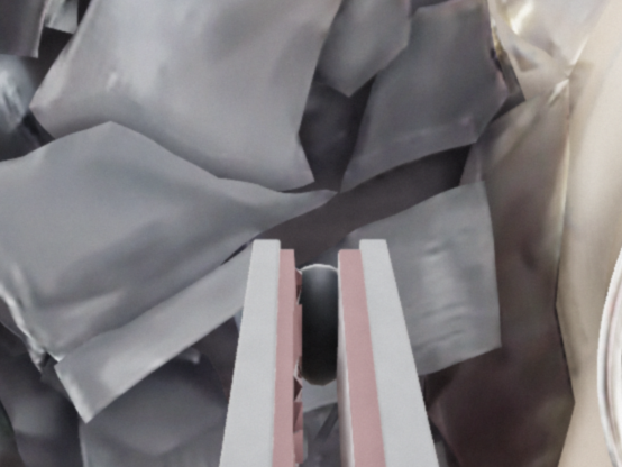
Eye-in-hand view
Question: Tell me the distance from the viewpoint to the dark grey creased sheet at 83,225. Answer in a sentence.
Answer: In this image, the depth of the dark grey creased sheet at 83,225 is roughly 15.8 cm.

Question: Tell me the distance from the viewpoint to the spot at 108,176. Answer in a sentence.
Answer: In this image, the depth of the spot at 108,176 is roughly 15.9 cm.

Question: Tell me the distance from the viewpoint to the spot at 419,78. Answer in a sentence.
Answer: In this image, the depth of the spot at 419,78 is roughly 19.7 cm.

